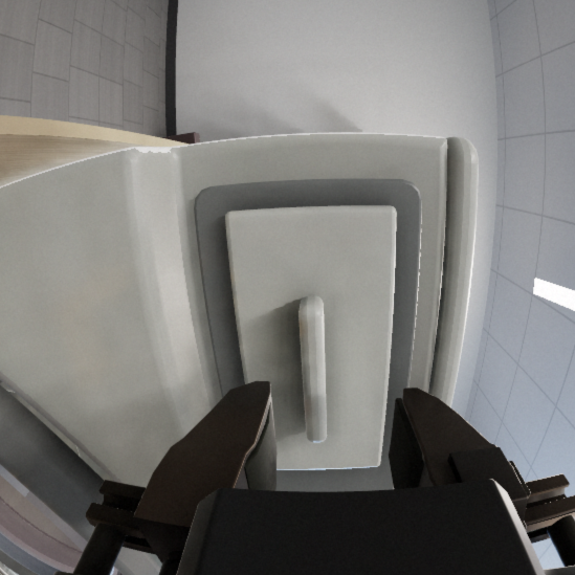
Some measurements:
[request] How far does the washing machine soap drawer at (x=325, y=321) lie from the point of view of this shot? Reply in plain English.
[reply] It's 11 cm away.
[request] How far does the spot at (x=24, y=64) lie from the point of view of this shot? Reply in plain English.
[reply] It's 107 cm away.
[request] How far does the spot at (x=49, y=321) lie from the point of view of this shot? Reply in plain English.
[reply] It's 10 cm away.
